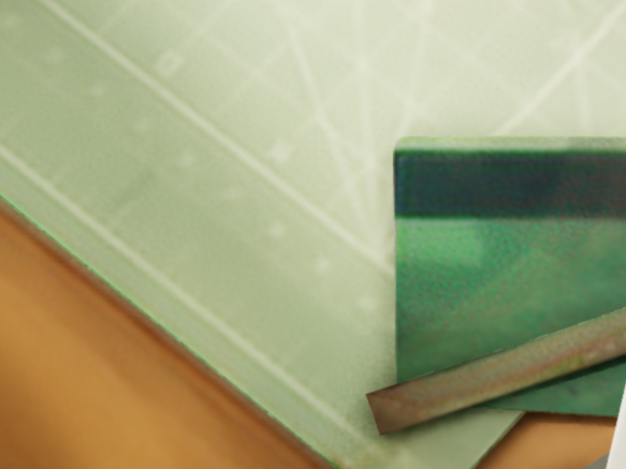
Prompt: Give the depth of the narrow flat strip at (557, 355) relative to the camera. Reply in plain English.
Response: From the lens, the narrow flat strip at (557, 355) is about 649mm away.

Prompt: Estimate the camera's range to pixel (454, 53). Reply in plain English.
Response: Pixel (454, 53) sits 676mm from the camera.

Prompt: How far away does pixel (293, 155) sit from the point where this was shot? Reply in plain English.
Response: From the viewpoint of this photo, pixel (293, 155) is 670mm away.

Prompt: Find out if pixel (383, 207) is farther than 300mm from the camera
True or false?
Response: true

